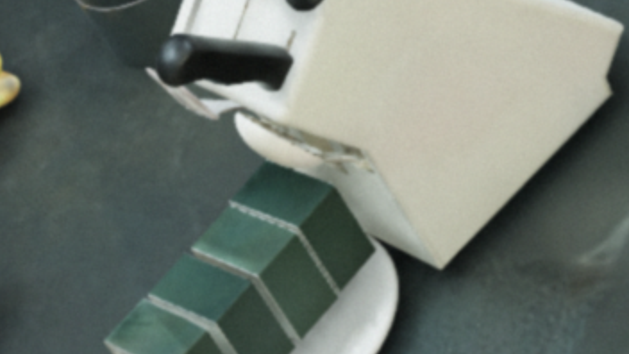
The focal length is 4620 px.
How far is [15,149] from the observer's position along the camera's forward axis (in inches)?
69.42

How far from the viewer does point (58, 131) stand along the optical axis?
69.25 inches

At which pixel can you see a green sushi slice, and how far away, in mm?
(349, 252), 1605 mm

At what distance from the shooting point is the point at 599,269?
1.57 meters

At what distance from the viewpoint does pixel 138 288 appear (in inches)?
65.92

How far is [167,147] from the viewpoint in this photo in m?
1.72

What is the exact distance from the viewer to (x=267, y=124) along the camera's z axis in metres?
1.57

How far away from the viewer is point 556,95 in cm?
160.7

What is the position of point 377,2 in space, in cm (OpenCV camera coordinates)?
(2.1, -5.8, 154.5)

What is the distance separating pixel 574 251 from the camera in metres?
1.59

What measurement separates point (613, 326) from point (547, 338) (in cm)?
2.4

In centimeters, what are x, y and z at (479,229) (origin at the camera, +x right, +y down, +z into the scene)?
(5.7, 1.8, 160.6)
